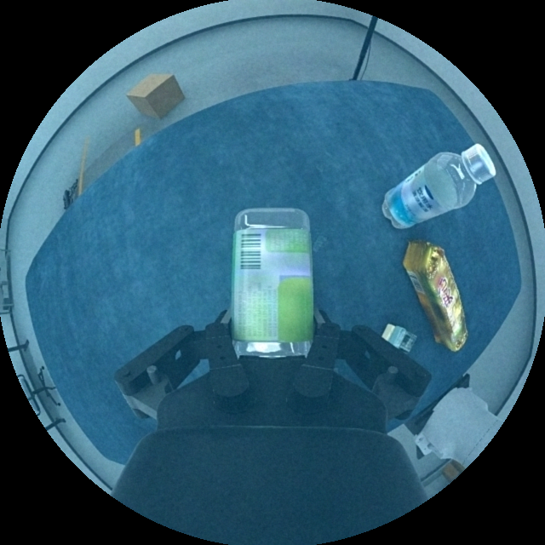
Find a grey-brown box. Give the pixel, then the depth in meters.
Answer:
(169, 91), 0.851 meters

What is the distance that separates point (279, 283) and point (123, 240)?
27.0cm

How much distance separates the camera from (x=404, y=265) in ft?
0.72

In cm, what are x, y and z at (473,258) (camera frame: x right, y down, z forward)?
(39.7, -2.8, 22.5)

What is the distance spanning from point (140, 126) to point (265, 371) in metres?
2.02

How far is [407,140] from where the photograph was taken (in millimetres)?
231

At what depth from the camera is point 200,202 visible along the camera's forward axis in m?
0.23

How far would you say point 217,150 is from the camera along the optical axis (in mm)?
233

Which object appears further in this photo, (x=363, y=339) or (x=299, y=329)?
(x=299, y=329)

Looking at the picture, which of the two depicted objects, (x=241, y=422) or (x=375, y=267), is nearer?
(x=241, y=422)

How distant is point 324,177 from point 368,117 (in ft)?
0.61

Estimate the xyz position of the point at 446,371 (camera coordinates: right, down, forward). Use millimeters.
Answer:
(336, 192, 220)

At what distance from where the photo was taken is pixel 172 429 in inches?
0.90

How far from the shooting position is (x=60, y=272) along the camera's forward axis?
233 millimetres

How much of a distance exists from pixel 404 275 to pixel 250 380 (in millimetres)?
256

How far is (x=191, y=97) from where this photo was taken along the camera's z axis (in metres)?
1.03

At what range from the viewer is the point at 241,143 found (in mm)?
233

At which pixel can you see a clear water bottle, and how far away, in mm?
[450,174], 97 mm
